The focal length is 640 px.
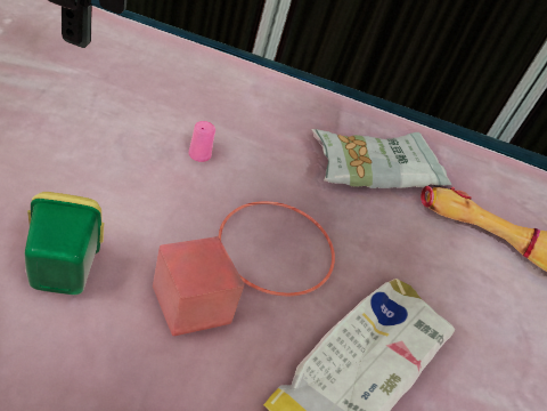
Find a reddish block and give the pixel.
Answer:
[206,298]

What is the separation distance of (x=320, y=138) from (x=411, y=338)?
0.323 m

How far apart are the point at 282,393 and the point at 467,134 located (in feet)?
1.929

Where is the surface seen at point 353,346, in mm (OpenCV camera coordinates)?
(83, 146, 674)

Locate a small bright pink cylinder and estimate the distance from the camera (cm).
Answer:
(201, 140), 82.8 cm

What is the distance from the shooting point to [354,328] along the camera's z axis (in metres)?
0.687

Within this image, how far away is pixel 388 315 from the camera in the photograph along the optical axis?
2.389 feet

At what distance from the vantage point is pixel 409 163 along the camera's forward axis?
915 mm

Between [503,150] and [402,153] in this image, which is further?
[503,150]

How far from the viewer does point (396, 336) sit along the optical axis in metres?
0.697

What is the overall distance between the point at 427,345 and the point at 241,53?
578 mm

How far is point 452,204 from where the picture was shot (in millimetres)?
865

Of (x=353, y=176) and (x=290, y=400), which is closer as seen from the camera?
(x=290, y=400)

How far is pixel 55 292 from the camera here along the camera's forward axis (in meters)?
0.658

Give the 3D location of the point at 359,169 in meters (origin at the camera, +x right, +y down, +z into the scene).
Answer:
(0.116, -0.049, 0.878)

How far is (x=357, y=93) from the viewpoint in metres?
1.050

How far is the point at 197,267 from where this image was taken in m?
0.638

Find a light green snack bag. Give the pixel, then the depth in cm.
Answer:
(391,164), 89.6 cm

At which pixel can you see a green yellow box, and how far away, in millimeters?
(52, 262), 607 millimeters

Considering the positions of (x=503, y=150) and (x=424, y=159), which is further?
(x=503, y=150)

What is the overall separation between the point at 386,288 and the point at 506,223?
228 millimetres
